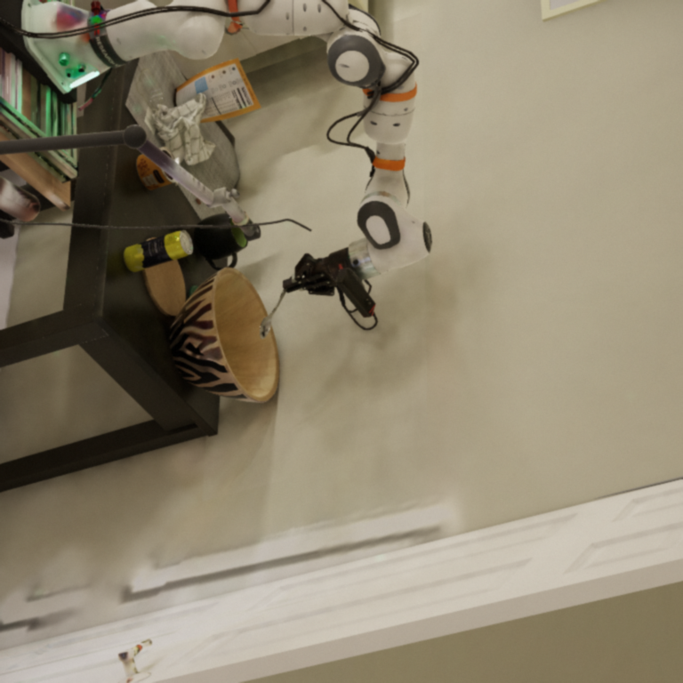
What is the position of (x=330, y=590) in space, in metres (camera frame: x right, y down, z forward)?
(-0.022, 0.487, 3.940)

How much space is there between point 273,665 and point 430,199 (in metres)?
1.531

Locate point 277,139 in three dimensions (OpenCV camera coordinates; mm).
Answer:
(-161, -506, 5024)

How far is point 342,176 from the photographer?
4839 millimetres

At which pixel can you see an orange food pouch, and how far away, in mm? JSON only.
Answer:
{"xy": [224, 97], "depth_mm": 4778}

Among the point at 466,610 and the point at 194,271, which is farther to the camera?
the point at 194,271

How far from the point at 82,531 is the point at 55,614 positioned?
0.683 ft

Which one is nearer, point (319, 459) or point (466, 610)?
point (466, 610)

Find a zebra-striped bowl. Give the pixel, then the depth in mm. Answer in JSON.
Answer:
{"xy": [207, 350], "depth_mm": 4337}

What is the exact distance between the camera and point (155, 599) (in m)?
4.363

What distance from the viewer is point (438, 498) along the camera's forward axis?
4.164m

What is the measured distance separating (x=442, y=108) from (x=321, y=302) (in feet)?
1.899

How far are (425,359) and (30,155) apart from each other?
962 millimetres

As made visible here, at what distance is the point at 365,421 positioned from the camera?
14.342ft

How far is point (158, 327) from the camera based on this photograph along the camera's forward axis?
4.424 m

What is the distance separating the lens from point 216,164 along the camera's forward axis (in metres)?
4.937

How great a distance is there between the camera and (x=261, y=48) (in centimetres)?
499.4

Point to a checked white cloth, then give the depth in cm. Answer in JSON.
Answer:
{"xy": [186, 130], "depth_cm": 468.7}

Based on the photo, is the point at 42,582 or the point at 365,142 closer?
the point at 42,582

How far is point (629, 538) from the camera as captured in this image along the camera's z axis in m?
3.508
